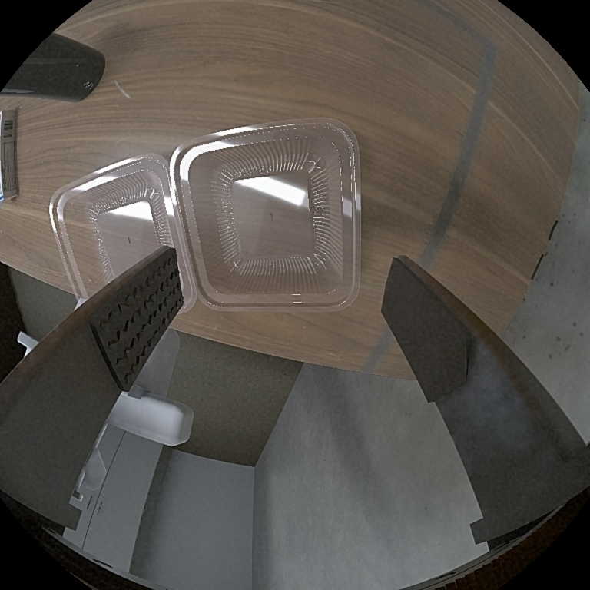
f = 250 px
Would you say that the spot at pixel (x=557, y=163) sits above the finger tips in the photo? Yes.
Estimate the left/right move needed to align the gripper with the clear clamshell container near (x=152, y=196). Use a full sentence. The side offset from the fingertips to the clear clamshell container near (x=152, y=196) works out to 13.7 centimetres left.
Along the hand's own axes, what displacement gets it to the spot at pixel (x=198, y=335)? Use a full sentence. The fingertips will meet the spot at pixel (x=198, y=335) after a gripper-frame move of 11.4 centimetres left, 14.4 centimetres down and 15.0 centimetres forward.
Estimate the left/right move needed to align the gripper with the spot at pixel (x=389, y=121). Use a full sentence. The side offset from the fingertips to the spot at pixel (x=389, y=121) works out to 9.6 centimetres right.
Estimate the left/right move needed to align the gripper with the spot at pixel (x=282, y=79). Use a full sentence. The side offset from the fingertips to the spot at pixel (x=282, y=79) works out to 0.4 centimetres left.
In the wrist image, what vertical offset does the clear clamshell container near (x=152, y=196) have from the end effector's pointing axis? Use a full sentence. In the wrist view, the vertical jog that puts the tool tip in line with the clear clamshell container near (x=152, y=196) is 2.9 centimetres up.
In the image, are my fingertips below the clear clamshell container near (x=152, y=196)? Yes.
